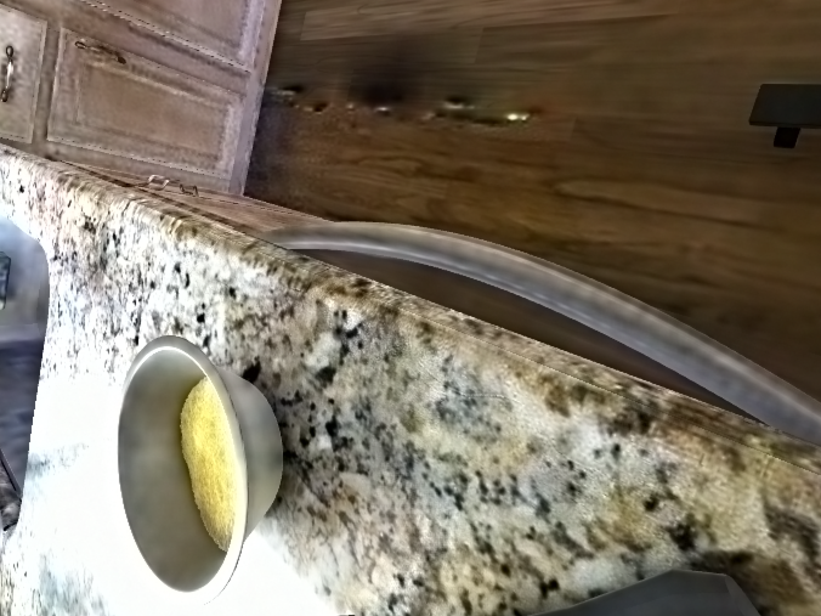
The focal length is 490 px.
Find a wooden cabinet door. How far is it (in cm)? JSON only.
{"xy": [131, 118], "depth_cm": 140.4}
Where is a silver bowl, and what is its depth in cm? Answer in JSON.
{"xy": [162, 548], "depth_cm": 27.9}
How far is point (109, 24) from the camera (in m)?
1.309
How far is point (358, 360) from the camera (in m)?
0.240
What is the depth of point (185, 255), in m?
0.354
